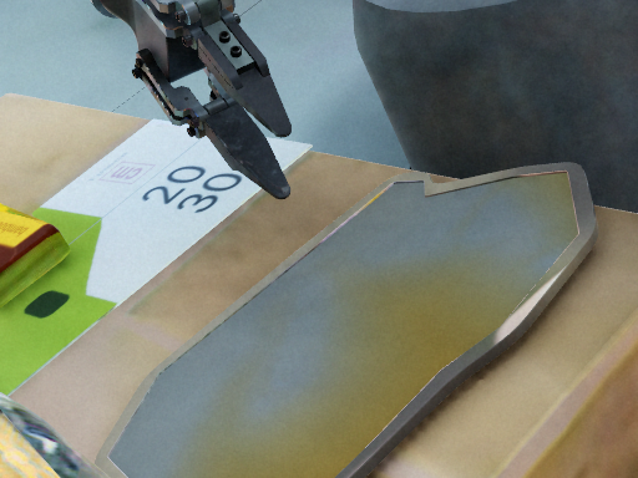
From where this photo was taken, how far away is the spot at (518, 436), in cm? No need to be exact. -> Approximately 41 cm
If I'm looking through this camera, how far away is the spot at (451, 82), in cm? No need to be exact. -> Approximately 69 cm
How far is the spot at (384, 178) from where the picture was taken, in cm? No need to be exact. -> Approximately 60 cm
Give the depth of the spot at (111, 313) relative to the camera. Use cm. No need to be exact. -> Approximately 60 cm
How far away from the viewer does the spot at (558, 347) sit, in cm? No need to be exact. -> Approximately 44 cm
Guess how far the spot at (158, 417) is from the lens. Use cm. No need to be exact. -> Approximately 50 cm
What distance separates the spot at (259, 194) from the camera, in cm? No need to be exact. -> Approximately 64 cm
Determine the distance from the spot at (158, 417) to the spot at (451, 82). Use cm. No need to be exact. -> Approximately 30 cm
